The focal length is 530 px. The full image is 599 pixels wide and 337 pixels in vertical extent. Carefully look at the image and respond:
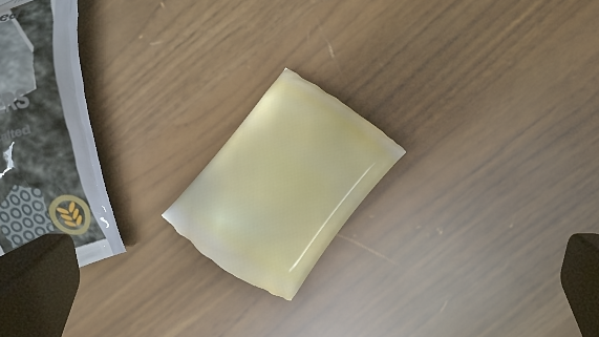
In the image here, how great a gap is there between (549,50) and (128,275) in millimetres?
249

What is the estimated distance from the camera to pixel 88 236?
0.281 meters

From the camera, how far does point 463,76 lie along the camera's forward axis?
0.270 metres

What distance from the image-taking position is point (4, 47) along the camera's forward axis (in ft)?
0.885

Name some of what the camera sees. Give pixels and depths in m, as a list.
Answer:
- package (27, 64): 0.271 m

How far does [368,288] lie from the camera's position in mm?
270

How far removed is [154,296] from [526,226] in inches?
7.68

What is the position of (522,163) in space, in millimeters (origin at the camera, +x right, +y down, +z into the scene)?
(109, -3, 261)

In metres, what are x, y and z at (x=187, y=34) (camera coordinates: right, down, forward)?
(-0.064, -0.076, 0.301)

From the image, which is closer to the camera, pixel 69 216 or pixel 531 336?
pixel 531 336

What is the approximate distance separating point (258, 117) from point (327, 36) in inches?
2.37

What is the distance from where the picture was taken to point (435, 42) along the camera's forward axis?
27.4cm

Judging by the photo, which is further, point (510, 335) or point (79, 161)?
point (79, 161)

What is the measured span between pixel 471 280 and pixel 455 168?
5.5 centimetres

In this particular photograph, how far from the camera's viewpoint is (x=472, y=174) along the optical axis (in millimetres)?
265

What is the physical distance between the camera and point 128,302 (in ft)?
0.962

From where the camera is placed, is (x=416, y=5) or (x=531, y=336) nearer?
(x=531, y=336)

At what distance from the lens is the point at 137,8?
0.308 metres
